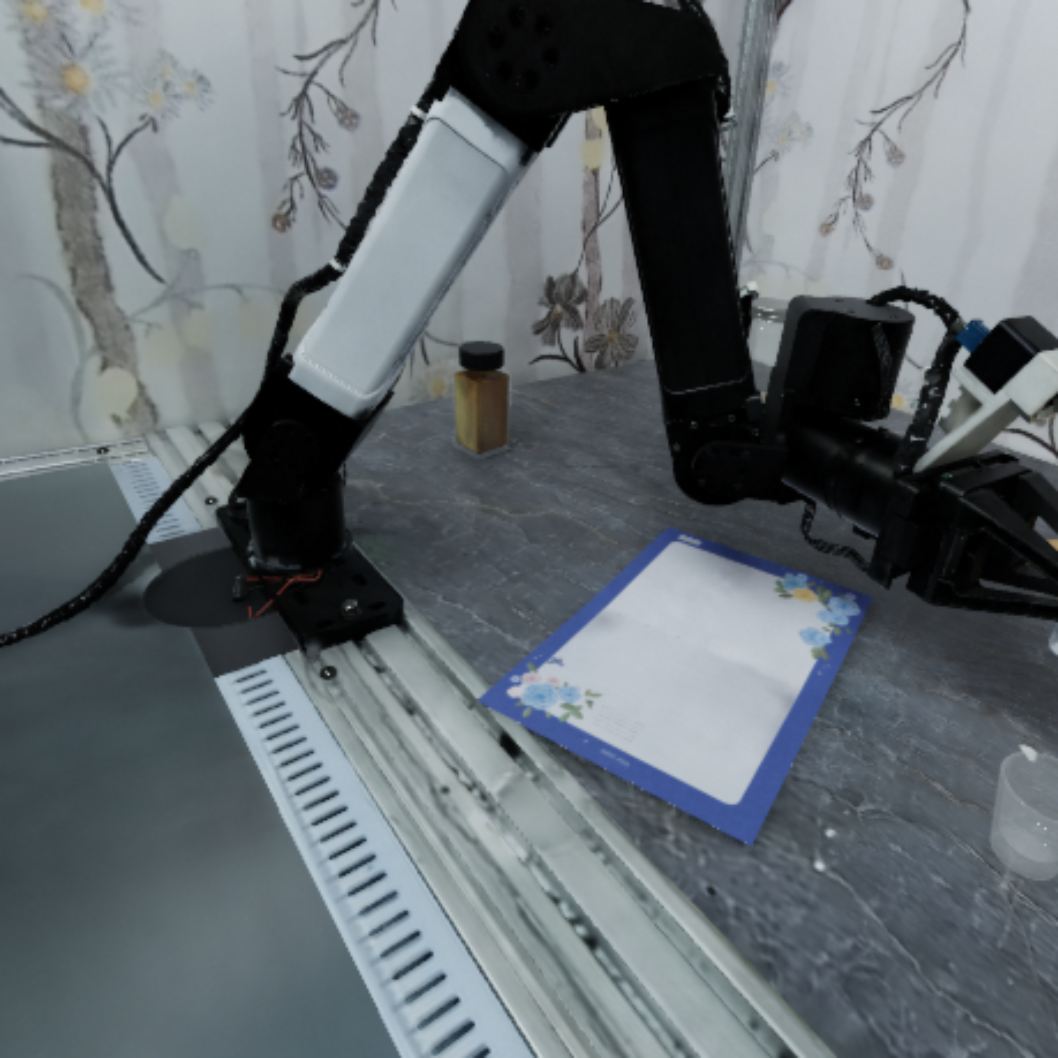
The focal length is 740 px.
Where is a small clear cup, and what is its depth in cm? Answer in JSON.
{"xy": [1036, 803], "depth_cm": 37.4}
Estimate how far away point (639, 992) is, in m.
0.306
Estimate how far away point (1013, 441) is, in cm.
90.3
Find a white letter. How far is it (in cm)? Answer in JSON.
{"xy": [658, 708], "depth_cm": 44.1}
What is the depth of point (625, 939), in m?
0.317
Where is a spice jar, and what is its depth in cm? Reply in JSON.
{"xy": [475, 436], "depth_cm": 73.1}
